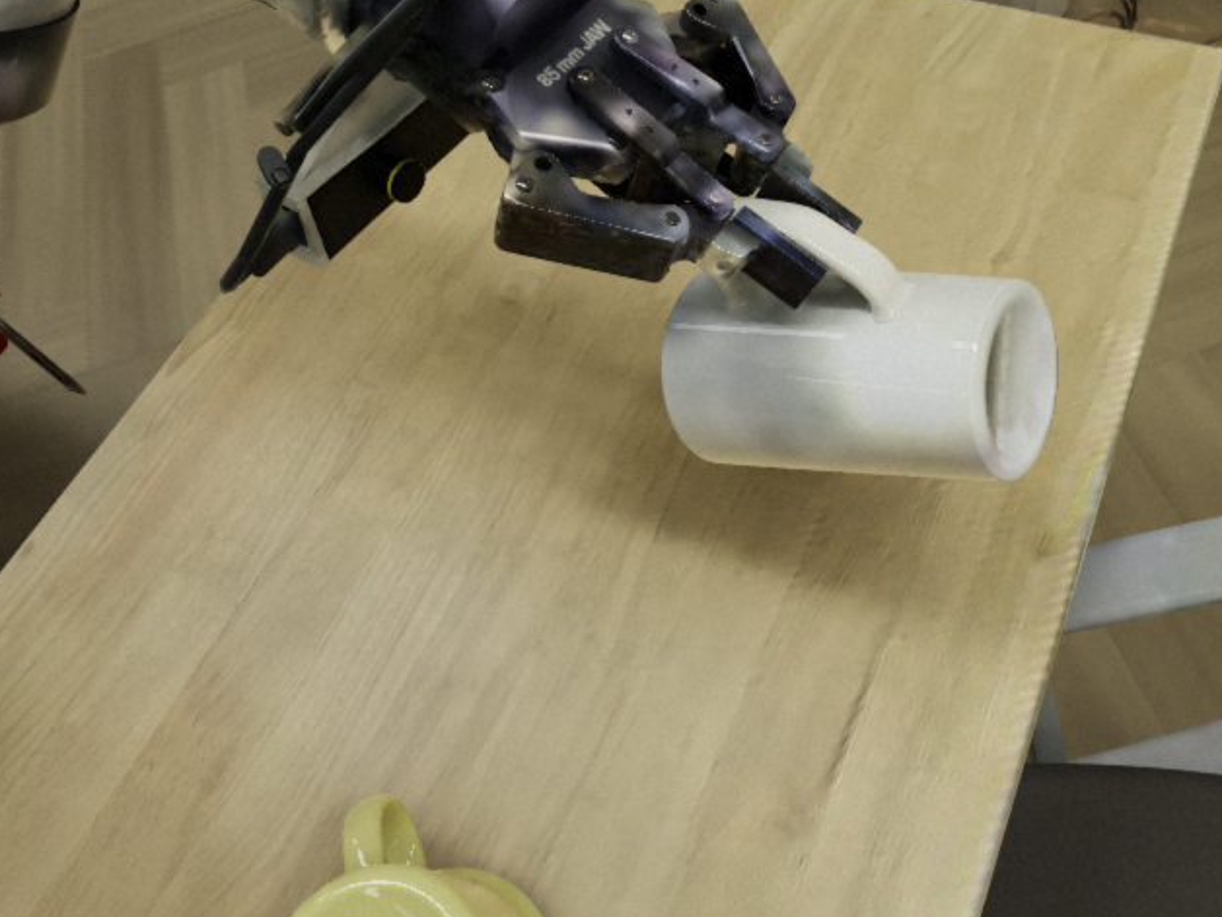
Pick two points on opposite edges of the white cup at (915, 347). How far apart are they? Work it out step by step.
Actual size ≈ 14.3 cm
Opposite edges: (667, 323), (1058, 362)
Size in the image = √((1058 - 667)² + (362 - 323)²) = 393 px
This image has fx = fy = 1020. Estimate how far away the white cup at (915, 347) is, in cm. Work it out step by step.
Distance = focal length × actual size / size in the image = 1020 × 14.3 / 393 = 37.1 cm
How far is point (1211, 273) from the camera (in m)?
1.329
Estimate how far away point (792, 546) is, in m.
0.496
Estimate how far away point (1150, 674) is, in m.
1.087
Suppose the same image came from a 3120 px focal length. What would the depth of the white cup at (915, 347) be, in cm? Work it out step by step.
Distance = focal length × actual size / size in the image = 3120 × 14.3 / 393 = 113.5 cm
